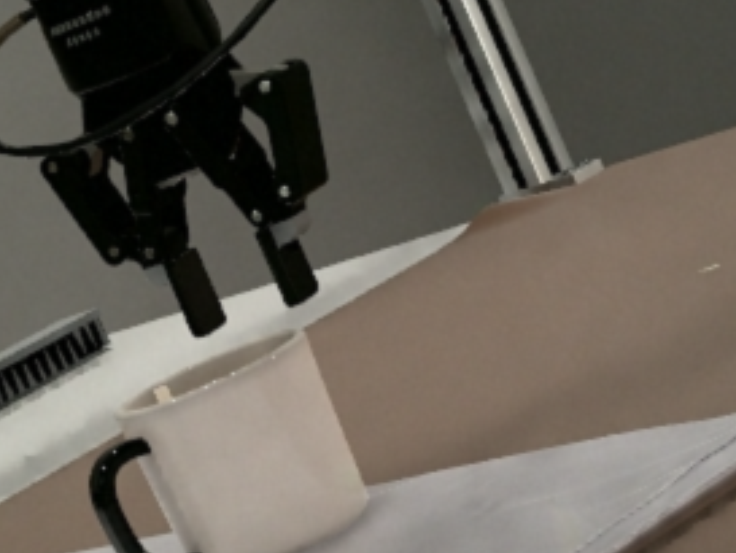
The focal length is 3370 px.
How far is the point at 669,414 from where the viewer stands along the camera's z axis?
149.1 cm

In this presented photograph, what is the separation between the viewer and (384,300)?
2278mm

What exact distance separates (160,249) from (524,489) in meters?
0.207

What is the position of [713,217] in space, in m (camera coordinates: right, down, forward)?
(0.206, -0.035, 2.008)

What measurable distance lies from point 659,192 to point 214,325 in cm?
73.3

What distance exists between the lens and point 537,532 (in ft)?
4.397

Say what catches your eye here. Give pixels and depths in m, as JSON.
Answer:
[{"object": "white mug", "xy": [238, 454], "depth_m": 1.509}]

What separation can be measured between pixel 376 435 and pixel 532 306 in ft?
0.770

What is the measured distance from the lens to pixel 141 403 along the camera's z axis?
157.5 centimetres

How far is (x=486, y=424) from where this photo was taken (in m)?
1.658

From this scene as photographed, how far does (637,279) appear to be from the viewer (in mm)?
1901

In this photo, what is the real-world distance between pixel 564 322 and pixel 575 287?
0.362ft

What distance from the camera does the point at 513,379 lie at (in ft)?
5.756

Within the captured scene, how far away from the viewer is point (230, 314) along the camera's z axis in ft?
8.850

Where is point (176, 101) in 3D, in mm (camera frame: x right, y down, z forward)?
(-85, -78, 1492)
